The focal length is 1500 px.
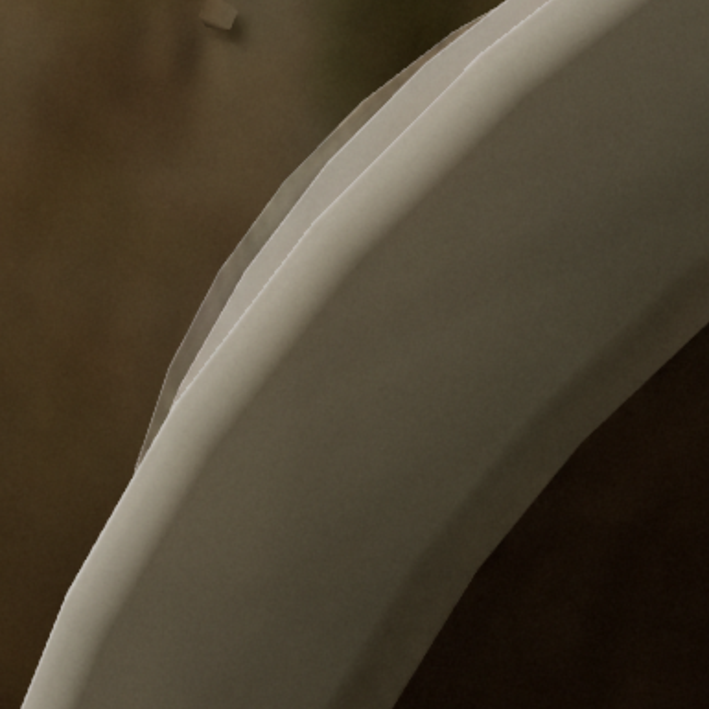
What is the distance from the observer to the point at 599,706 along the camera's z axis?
12.7 cm

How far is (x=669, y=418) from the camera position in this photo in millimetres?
120

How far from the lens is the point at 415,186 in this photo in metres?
0.053

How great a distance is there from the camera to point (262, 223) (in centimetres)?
12.1

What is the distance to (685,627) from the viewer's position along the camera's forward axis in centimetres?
12.7

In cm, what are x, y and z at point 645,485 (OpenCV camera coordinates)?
(2.3, 1.0, 12.2)

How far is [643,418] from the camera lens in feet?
0.392

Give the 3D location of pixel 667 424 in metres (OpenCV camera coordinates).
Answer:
(0.024, 0.005, 0.120)

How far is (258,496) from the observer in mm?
56

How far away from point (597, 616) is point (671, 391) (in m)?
0.020

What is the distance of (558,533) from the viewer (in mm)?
121

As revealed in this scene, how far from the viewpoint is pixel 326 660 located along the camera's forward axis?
59 millimetres

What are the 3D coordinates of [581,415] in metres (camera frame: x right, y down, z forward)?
(0.009, 0.002, 0.058)

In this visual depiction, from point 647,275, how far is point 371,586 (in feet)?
0.052

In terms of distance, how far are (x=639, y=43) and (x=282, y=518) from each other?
0.071ft
